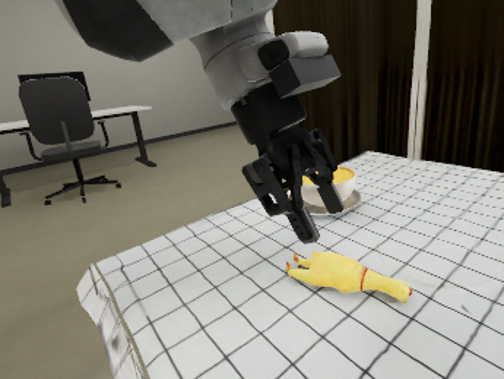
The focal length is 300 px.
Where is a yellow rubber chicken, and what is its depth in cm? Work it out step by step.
Position in the image: (335, 265)
Edge pixels: (296, 263), (411, 289)
Apparent size = sqrt((411 - 296)^2 + (289 - 263)^2) = 118 px
Actual size ≈ 13.7 cm
Distance from the camera = focal length * actual size / apparent size = 300 * 13.7 / 118 = 34.8 cm
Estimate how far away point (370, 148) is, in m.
1.042
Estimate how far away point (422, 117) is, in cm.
101.2
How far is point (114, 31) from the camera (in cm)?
20.0
